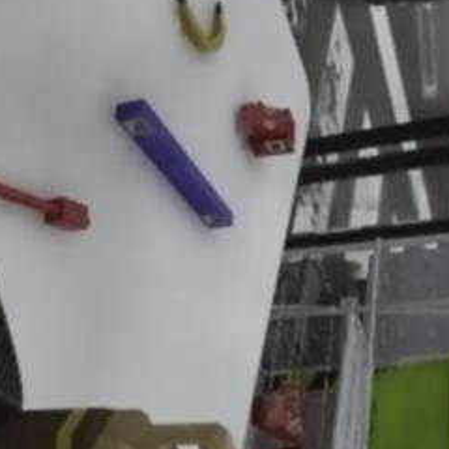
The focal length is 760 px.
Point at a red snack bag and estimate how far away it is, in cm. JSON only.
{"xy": [272, 408], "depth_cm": 170.7}
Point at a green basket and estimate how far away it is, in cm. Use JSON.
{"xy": [416, 408], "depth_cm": 161.2}
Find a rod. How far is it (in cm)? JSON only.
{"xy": [60, 216], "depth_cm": 36.1}
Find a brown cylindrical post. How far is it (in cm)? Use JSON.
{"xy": [55, 438], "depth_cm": 17.5}
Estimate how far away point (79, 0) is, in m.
0.408
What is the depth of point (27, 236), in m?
0.354
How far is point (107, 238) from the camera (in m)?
0.418
